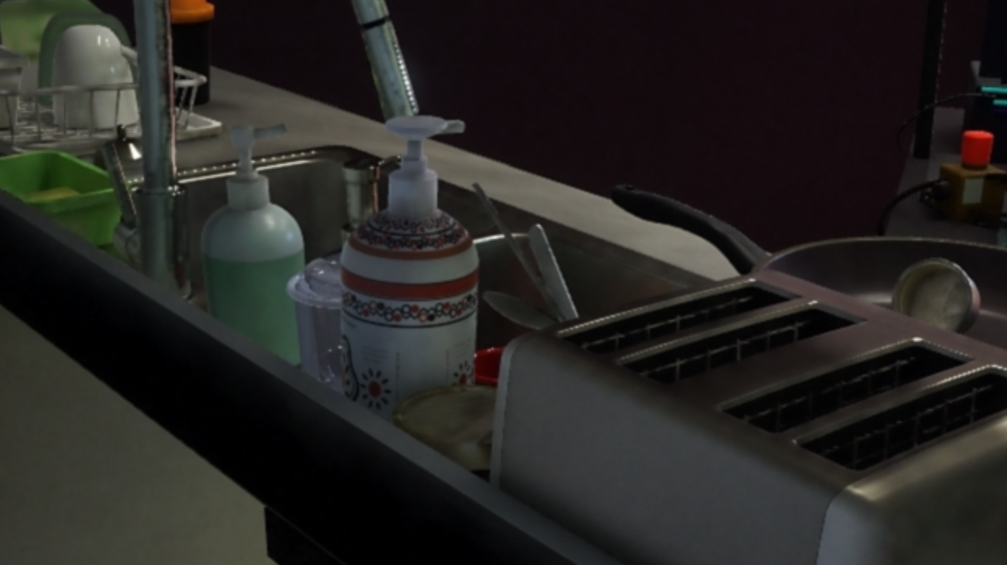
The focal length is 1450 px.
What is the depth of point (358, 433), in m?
0.83
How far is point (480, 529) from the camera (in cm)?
75.3
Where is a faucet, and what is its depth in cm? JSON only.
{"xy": [158, 233], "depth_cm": 126.7}
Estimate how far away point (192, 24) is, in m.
2.02
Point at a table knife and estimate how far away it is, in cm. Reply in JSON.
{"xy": [558, 292], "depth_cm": 92.0}
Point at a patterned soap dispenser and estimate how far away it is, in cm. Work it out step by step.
Location: (403, 331)
Edge pixels: (340, 269), (477, 269)
Size in pixels = 477 - 340 = 137 px
Physical size ≈ 8.5 cm
Depth = focal length × physical size / size in pixels = 1450 × 8.5 / 137 = 90.0 cm
